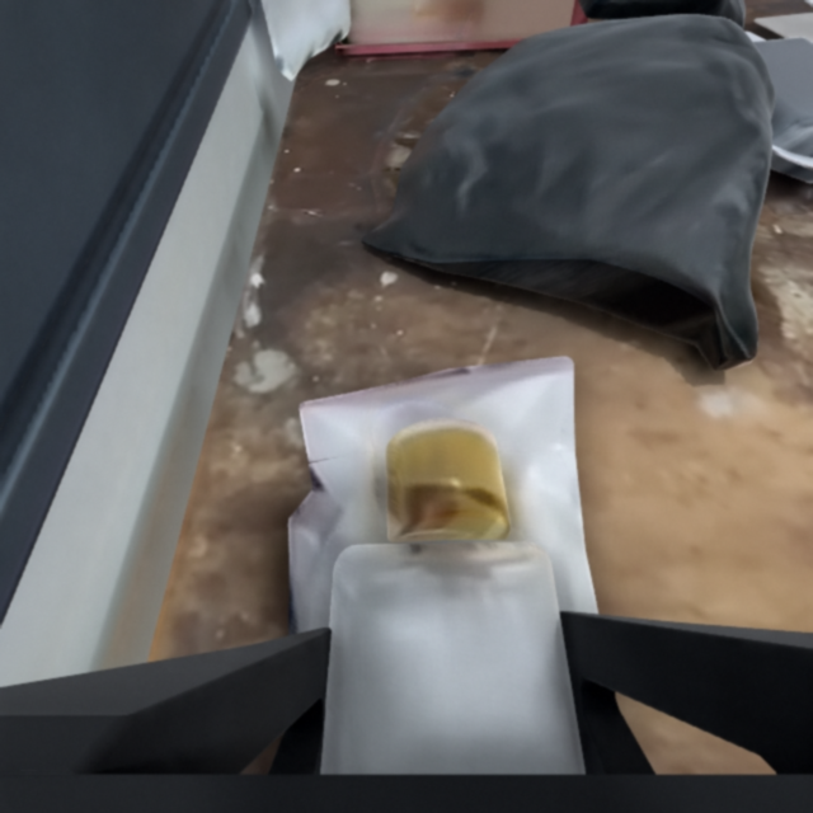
camera to the black pouch near (x=600, y=147) distance pls
A) 0.294 metres
B) 0.079 metres
C) 0.152 metres
-> C) 0.152 metres
how much to nudge the hand left or right for the black pouch near (x=600, y=147)
A) right 0.048 metres
B) left 0.048 metres
-> A) right 0.048 metres
To aim the TCP right at the black pouch near (x=600, y=147), is that up or down in the image?
A) up
B) down
-> A) up
